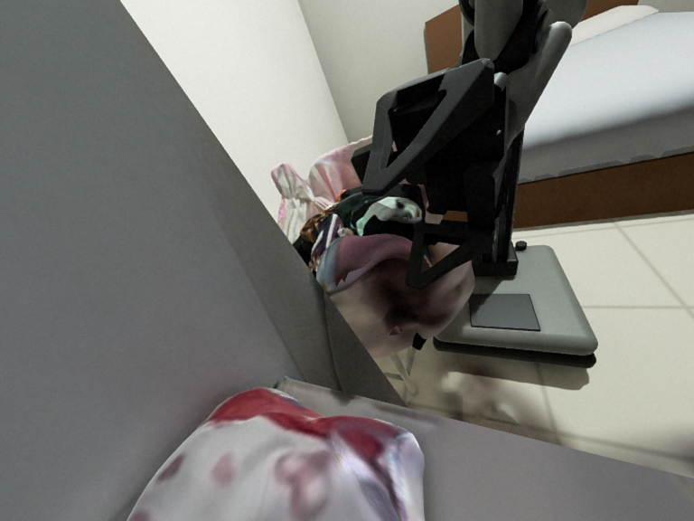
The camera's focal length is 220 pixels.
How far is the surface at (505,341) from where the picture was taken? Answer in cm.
74.2 cm
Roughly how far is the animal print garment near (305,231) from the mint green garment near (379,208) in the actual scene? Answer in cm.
26.2 cm
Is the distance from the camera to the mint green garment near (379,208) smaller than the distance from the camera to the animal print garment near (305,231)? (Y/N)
Y
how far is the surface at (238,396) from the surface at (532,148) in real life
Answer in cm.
137.8 cm
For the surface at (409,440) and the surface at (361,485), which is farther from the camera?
The surface at (409,440)
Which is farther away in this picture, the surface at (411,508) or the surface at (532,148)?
The surface at (532,148)
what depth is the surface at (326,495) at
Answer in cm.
6.7 cm
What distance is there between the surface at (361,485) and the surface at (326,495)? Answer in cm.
1.1 cm
